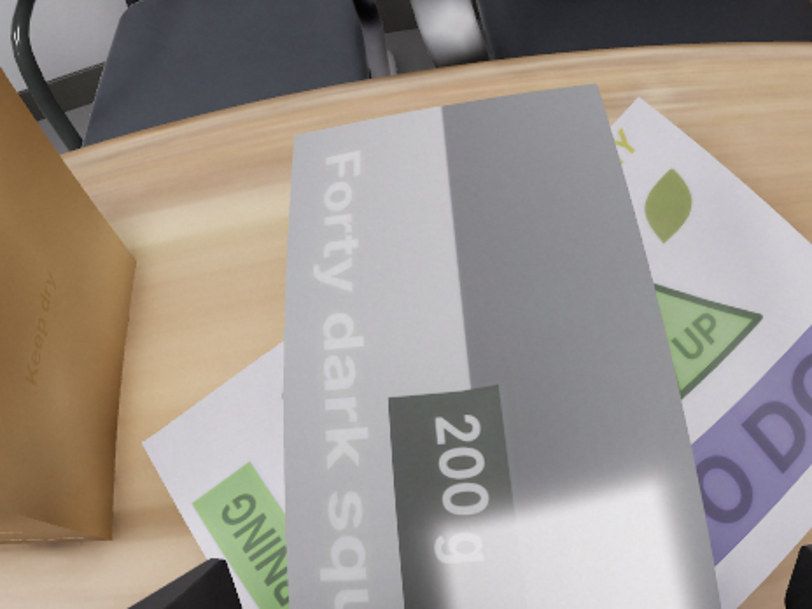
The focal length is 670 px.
In the gripper frame, the vertical correction needed to align with the point at (97, 331) is 1.3 centimetres up.
Compared with the jaws, the point at (179, 384) is off to the left.
The off-center distance of the point at (97, 398) from the gripper centerline is 11.8 centimetres left.
Measured against the claw, the point at (97, 331) lies left.
The point at (97, 331) has a depth from the camera of 17.6 centimetres.
Measured along the approach axis, the fingertips are short of the point at (179, 384) by 8.6 centimetres.
